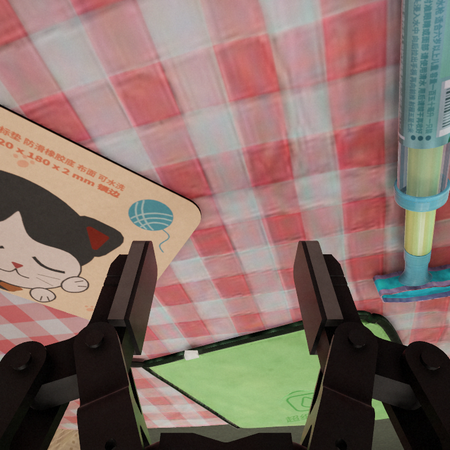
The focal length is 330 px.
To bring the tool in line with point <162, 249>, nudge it left.
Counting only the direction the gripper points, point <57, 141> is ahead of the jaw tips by 10.6 centimeters.
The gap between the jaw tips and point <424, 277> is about 20.1 centimeters.
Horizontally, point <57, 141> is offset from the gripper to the left.
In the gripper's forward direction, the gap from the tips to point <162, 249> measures 10.3 centimeters.
